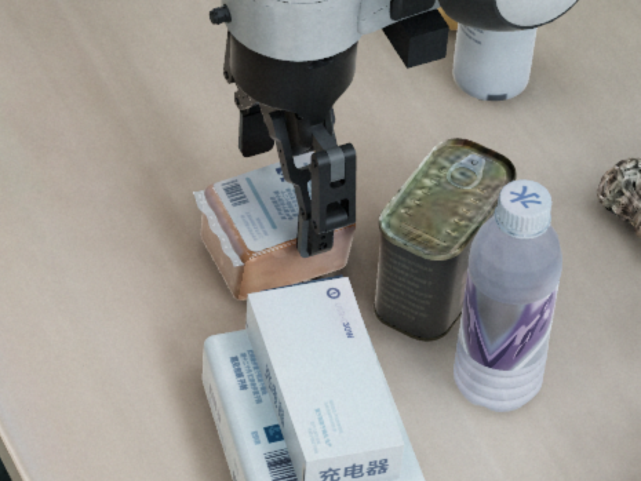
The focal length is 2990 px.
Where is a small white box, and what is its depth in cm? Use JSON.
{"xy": [317, 393], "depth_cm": 173.6}
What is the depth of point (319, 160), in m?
1.75
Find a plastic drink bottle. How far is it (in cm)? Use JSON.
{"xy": [521, 316], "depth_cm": 175.6}
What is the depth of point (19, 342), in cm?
185.7
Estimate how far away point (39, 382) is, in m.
1.84
